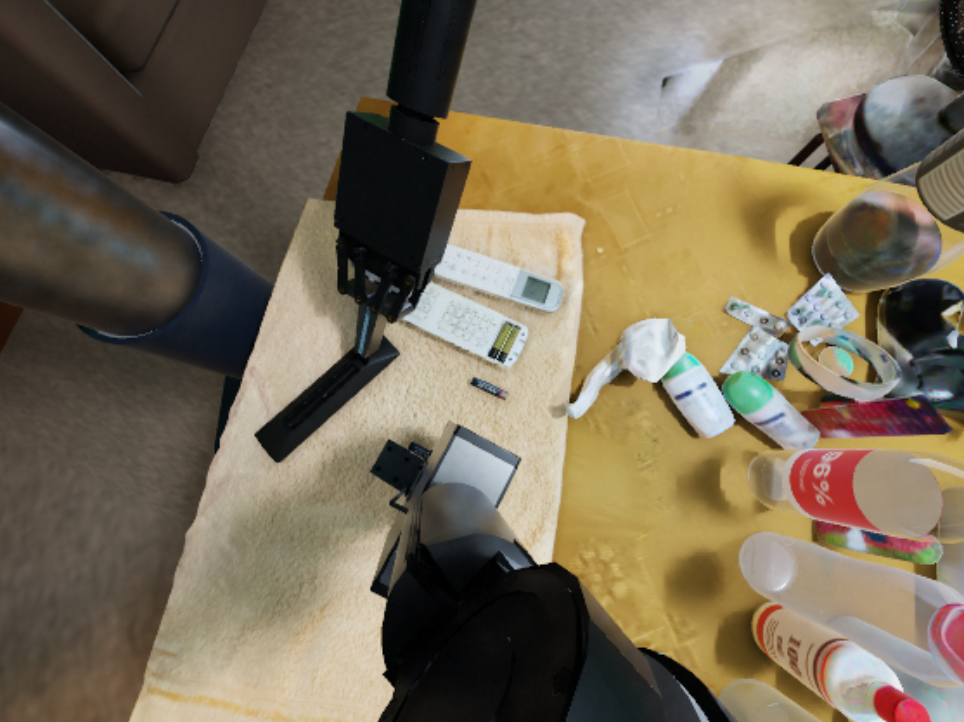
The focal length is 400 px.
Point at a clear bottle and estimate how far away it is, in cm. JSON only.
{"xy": [928, 496], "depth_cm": 25.0}
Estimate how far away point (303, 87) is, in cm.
153.5
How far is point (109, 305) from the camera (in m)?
0.36
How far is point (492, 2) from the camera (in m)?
1.61
